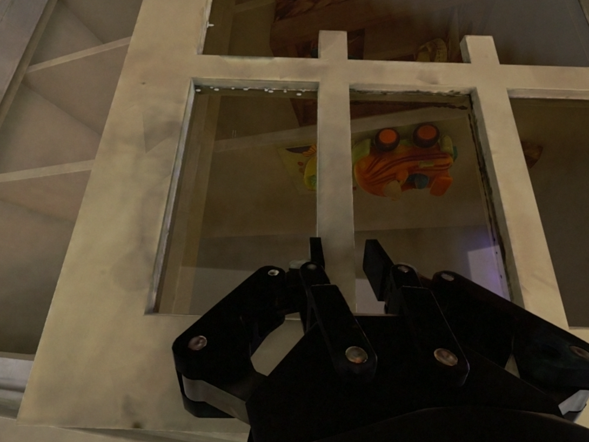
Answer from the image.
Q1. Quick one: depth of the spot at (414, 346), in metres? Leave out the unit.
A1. 0.083

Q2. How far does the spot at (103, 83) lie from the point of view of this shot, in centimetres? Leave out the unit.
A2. 63.8

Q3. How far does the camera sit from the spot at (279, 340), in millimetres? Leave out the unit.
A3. 155

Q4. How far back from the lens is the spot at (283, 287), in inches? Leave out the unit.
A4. 4.7

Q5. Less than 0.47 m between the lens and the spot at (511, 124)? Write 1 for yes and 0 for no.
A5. 1

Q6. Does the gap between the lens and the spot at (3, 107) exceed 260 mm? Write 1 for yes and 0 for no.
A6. 1

